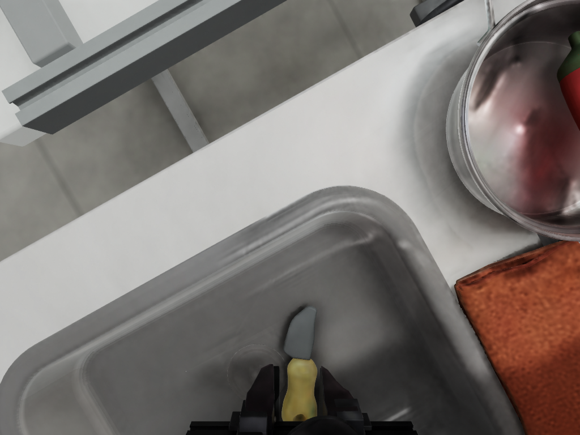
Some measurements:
[request] The spot at pixel 444,169 or the knife at 301,380, which one's closer?
[reply] the spot at pixel 444,169
[request] The spot at pixel 476,412 or the spot at pixel 498,76, which one's closer?
[reply] the spot at pixel 498,76
[request] The spot at pixel 477,206 or the spot at pixel 140,327, which one's closer?
[reply] the spot at pixel 477,206
[request] What's the distance to the spot at pixel 424,231 from the camera position? No need to be exact.
[reply] roughly 0.18m
[request] Depth to the spot at pixel 332,189, please. No need to be exact.
[reply] roughly 0.17m
[request] Please give distance of the spot at pixel 477,206 from the knife at 301,380. No need to be exact.
[reply] roughly 0.14m
